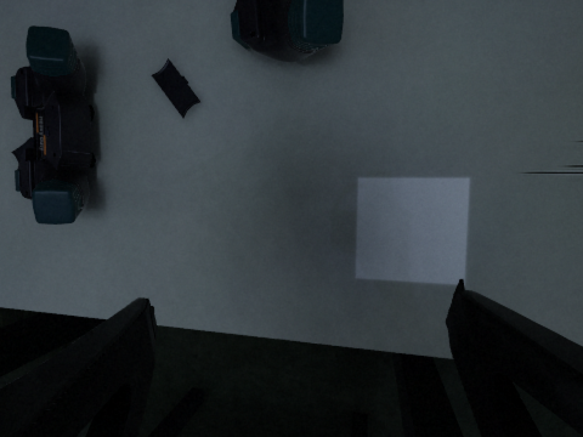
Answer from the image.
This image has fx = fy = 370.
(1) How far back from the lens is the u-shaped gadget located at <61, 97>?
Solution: 313 mm.
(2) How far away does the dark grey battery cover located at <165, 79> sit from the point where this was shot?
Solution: 330 mm.
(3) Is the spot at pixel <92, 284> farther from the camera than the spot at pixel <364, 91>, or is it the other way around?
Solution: The spot at pixel <92, 284>.
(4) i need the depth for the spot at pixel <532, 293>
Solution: 285 mm.
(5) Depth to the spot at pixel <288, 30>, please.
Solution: 254 mm.
